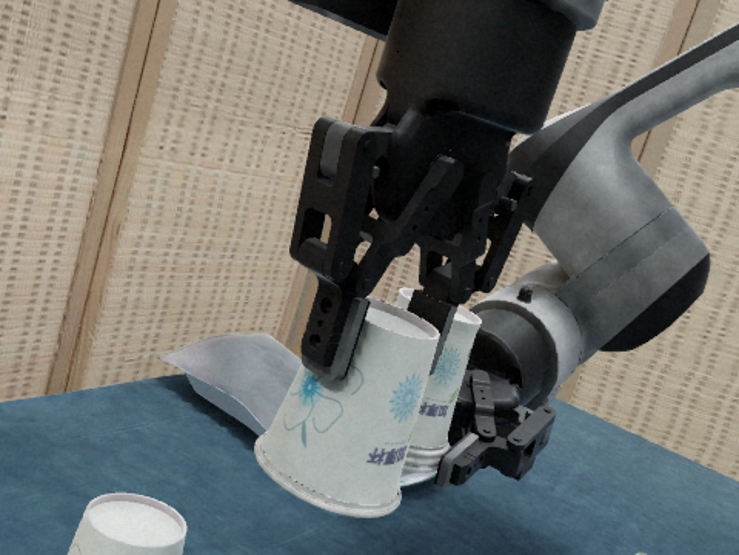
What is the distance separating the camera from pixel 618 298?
2.184 feet

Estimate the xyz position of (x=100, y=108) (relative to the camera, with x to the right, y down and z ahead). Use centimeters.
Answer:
(-34.3, -21.5, 113.4)

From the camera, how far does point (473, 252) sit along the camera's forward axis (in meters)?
0.401

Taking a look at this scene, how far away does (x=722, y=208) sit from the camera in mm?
1562

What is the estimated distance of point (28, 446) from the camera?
0.668 meters

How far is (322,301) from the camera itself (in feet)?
1.207

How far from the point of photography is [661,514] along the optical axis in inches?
38.45

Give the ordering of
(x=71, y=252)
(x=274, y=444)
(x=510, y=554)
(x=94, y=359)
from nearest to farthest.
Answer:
1. (x=274, y=444)
2. (x=510, y=554)
3. (x=71, y=252)
4. (x=94, y=359)

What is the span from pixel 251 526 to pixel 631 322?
1.056 ft

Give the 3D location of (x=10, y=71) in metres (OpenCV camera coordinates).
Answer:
(-0.408, -0.233, 1.006)

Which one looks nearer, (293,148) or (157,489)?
(157,489)

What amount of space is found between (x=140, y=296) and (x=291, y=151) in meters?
0.362

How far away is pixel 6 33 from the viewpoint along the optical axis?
98.8 cm

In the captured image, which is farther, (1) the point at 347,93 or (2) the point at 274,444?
(1) the point at 347,93

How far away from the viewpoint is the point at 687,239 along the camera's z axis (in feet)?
2.170

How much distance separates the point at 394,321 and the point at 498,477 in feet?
1.834

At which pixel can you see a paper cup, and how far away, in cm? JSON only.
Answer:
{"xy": [341, 441], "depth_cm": 38.0}

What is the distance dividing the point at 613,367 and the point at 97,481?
1172 mm
